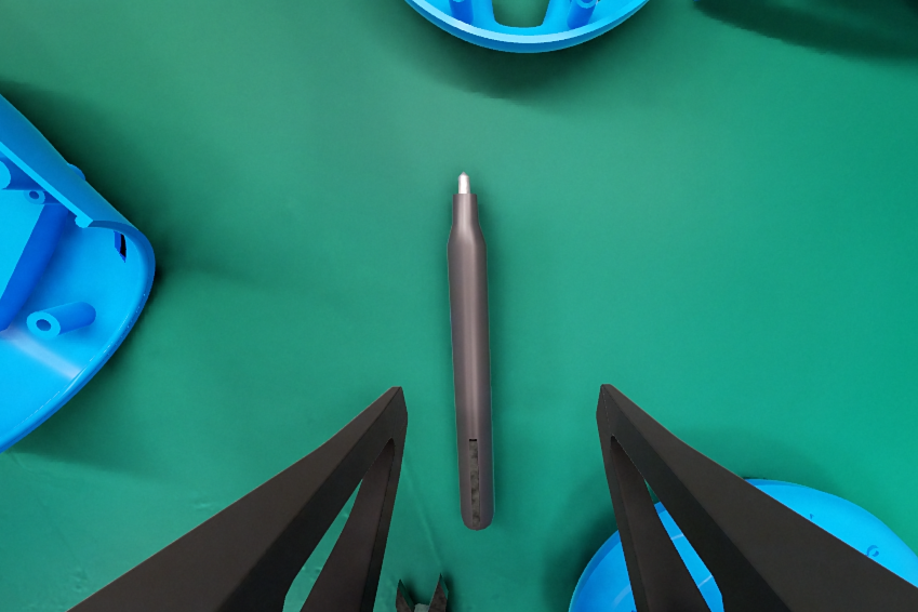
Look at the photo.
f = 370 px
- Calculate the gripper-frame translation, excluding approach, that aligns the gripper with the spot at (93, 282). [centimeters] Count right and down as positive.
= (-15.8, -1.8)
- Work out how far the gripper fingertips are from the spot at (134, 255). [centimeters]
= 14.3
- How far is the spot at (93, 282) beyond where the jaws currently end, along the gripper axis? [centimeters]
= 4.6
